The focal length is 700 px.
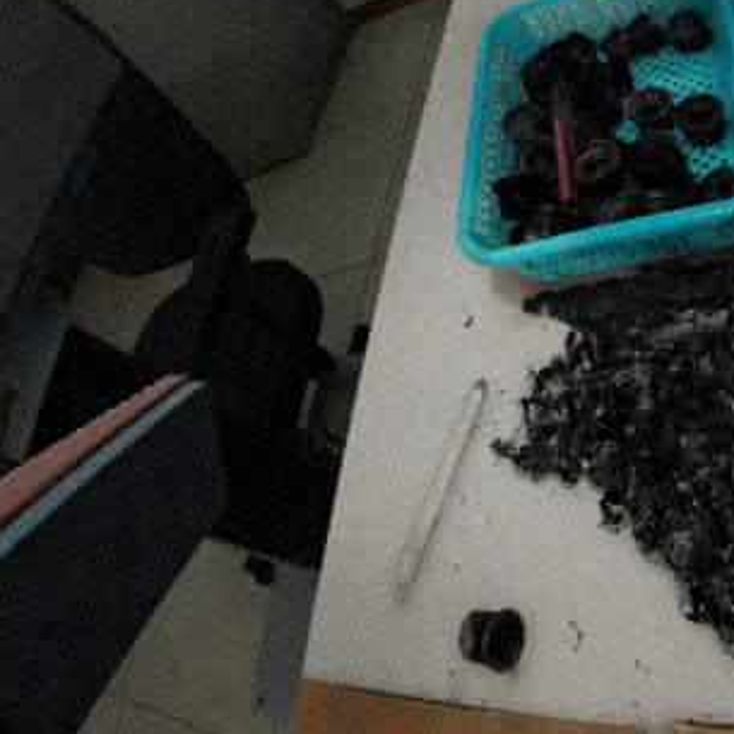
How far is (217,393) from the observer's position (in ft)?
3.67

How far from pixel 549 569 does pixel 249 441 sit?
474 mm

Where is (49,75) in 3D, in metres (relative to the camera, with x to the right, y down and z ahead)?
(-0.177, -0.165, 0.344)

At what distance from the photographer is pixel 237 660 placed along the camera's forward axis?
1499 mm

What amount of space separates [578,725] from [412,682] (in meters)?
0.12

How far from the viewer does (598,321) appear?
0.41 m

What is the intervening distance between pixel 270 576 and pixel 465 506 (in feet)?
3.83

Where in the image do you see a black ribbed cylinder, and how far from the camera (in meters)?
[593, 162], 0.453 meters

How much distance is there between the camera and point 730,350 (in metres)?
0.36

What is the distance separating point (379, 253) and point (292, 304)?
73.1 cm

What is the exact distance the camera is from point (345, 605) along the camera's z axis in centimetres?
47.0

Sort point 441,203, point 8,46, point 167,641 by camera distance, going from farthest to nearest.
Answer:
1. point 167,641
2. point 441,203
3. point 8,46

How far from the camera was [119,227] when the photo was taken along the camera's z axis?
116.3 centimetres

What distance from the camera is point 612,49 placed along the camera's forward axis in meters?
0.51

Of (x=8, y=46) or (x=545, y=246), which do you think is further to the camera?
(x=545, y=246)

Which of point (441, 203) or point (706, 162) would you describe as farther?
point (441, 203)

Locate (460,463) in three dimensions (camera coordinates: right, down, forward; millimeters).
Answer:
(63, 64, 463)

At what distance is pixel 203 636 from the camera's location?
5.244ft
